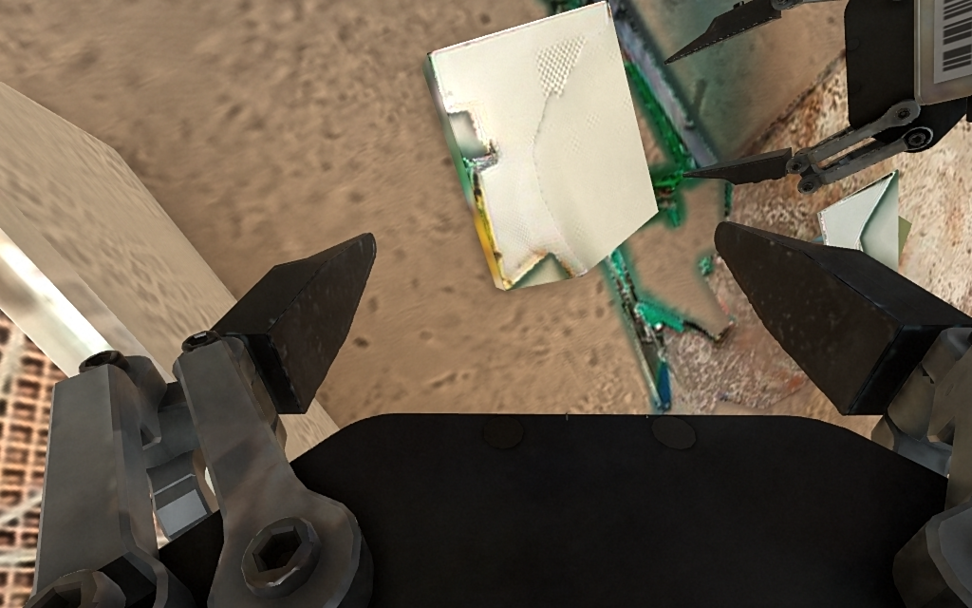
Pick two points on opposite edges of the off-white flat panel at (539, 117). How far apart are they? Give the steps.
True span ≈ 16.7 cm
Edge pixels: (513, 27), (585, 273)
Apparent span = √((585 − 513)² + (273 − 27)²) = 256 px
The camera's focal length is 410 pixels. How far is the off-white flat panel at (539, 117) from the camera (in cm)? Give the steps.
Distance = focal length × true span ÷ apparent span = 410 × 16.7 ÷ 256 = 26.7 cm
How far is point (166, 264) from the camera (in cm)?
18.9
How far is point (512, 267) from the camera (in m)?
0.280
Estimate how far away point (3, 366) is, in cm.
22.4
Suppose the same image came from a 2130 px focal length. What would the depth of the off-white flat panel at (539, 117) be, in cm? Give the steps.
Distance = focal length × true span ÷ apparent span = 2130 × 16.7 ÷ 256 = 138.9 cm
